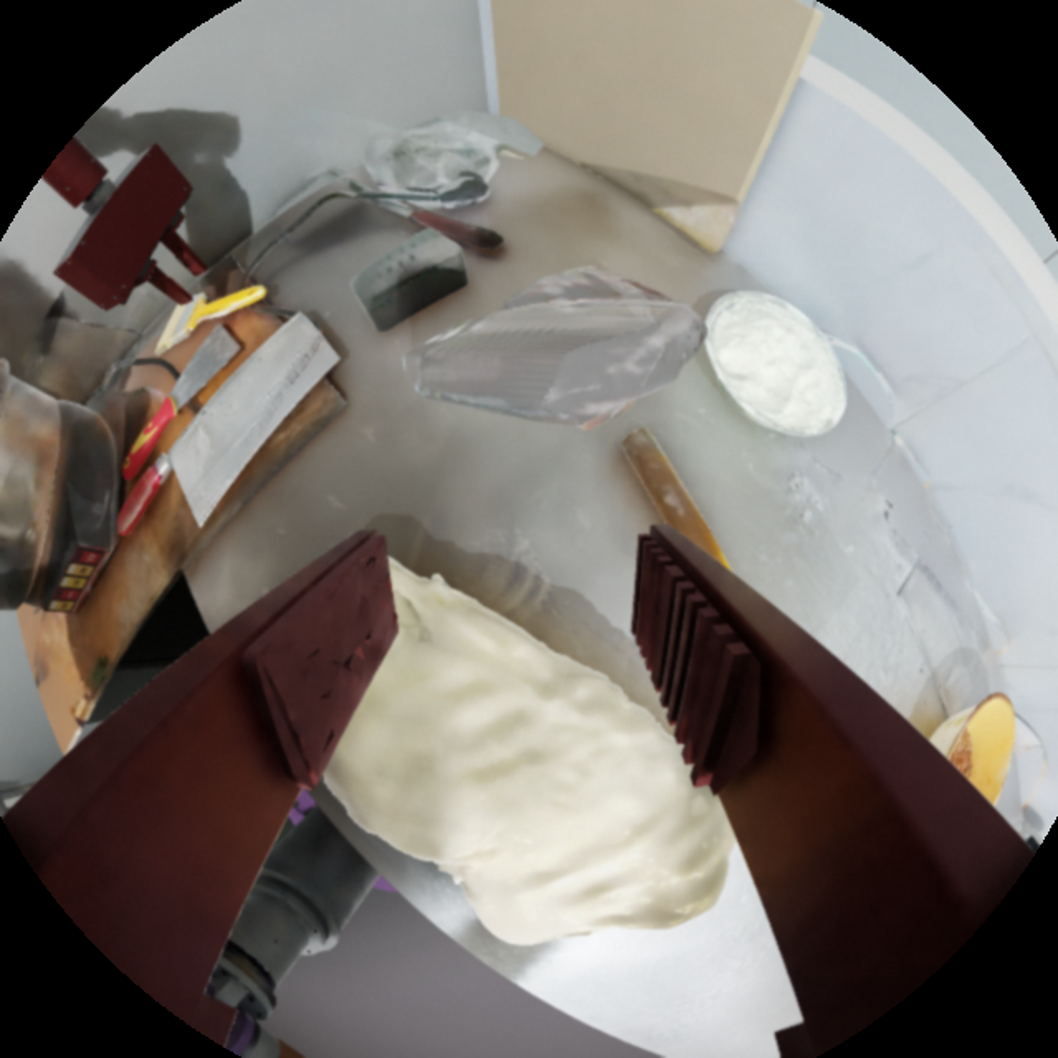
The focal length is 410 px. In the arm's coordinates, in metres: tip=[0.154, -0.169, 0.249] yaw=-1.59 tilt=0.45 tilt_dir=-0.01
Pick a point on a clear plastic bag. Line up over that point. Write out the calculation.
Clear plastic bag: pixel (554, 351)
Where the gripper would land: (530, 595)
Gap right in the image ≈ 0.016 m
Gap up in the image ≈ 0.133 m
Image right, in the arm's axes = (cos(yaw), sin(yaw)) = (cos(-1.59), sin(-1.59)) = (-0.019, -1.000)
Image up, in the arm's axes = (-sin(yaw), cos(yaw)) = (1.000, -0.019)
Move = gap right × image right + gap up × image up = 0.016 × (-0.019, -1.000) + 0.133 × (1.000, -0.019) = (0.133, -0.019) m
New position = tip + move = (0.154, -0.169) + (0.133, -0.019) = (0.287, -0.188) m
Length of the move = √(0.133² + (-0.019)²) = 0.134 m
Lined up before the move (within 0.02 m)? 0.134 ≥ 0.02, so no
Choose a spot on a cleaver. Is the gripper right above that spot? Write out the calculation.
Cleaver: pixel (300, 346)
Where the gripper would land: (530, 595)
Gap right in the image ≈ -0.221 m
Gap up in the image ≈ 0.232 m
Image right, in the arm's axes = (cos(yaw), sin(yaw)) = (cos(-1.59), sin(-1.59)) = (-0.019, -1.000)
Image up, in the arm's axes = (-sin(yaw), cos(yaw)) = (1.000, -0.019)
Move = gap right × image right + gap up × image up = -0.221 × (-0.019, -1.000) + 0.232 × (1.000, -0.019) = (0.236, 0.217) m
New position = tip + move = (0.154, -0.169) + (0.236, 0.217) = (0.390, 0.048) m
Length of the move = √(0.236² + 0.217²) = 0.321 m
Lined up (within 0.02 m)? 0.321 ≥ 0.02, so no
